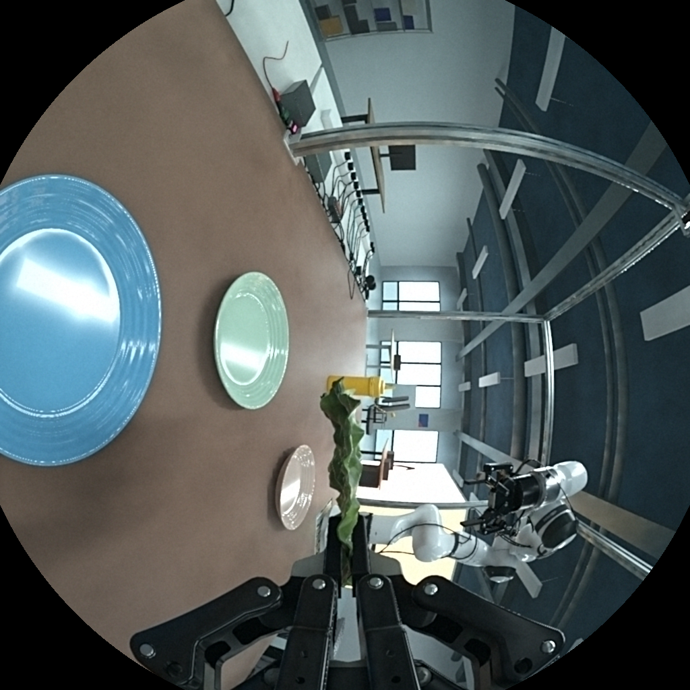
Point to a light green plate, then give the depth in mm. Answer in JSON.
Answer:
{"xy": [256, 315], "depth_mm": 397}

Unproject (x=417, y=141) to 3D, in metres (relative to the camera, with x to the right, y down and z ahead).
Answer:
(0.148, -0.414, 0.408)

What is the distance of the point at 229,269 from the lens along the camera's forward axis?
1.072 ft

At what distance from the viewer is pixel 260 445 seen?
412 millimetres

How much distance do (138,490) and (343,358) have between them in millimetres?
863

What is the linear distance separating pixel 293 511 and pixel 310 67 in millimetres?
1285

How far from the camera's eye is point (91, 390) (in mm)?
137

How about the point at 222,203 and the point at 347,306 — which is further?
the point at 347,306

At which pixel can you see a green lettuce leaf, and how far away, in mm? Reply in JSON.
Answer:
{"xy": [344, 463], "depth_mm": 87}

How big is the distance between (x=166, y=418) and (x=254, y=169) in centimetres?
38.9

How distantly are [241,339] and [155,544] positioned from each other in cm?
29.6

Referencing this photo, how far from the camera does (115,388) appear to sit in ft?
0.511

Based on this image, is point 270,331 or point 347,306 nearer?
point 270,331

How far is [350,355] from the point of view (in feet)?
3.752

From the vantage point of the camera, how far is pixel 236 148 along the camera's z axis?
29.3cm

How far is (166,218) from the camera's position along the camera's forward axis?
0.679ft

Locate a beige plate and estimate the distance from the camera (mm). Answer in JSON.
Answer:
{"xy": [292, 510], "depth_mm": 514}

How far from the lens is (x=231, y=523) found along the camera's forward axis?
0.306 meters

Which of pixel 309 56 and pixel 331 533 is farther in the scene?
pixel 309 56

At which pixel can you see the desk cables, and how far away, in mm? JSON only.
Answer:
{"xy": [351, 258], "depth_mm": 1091}

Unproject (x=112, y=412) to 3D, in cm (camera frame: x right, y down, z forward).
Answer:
(-18.5, 5.4, 14.6)
